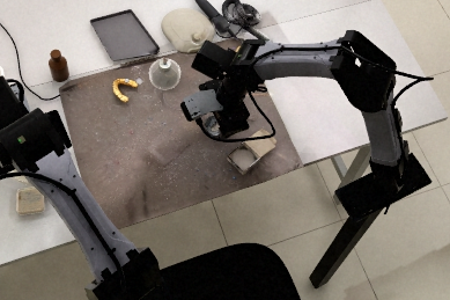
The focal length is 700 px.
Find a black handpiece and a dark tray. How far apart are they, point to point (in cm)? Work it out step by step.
Black handpiece: pixel (245, 21), depth ≈ 172.8 cm
Dark tray: pixel (115, 39), depth ≈ 166.9 cm
Offset across the image ≈ 31.6 cm
Depth offset = 172.8 − 166.9 = 5.9 cm
Straight-line distance = √(offset across the image² + depth offset²) = √(31.6² + 5.9²) = 32.1 cm
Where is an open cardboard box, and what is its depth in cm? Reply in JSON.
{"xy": [263, 146], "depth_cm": 155.8}
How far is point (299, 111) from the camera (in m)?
1.631
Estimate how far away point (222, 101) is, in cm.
145.2
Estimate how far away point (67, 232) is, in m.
1.420
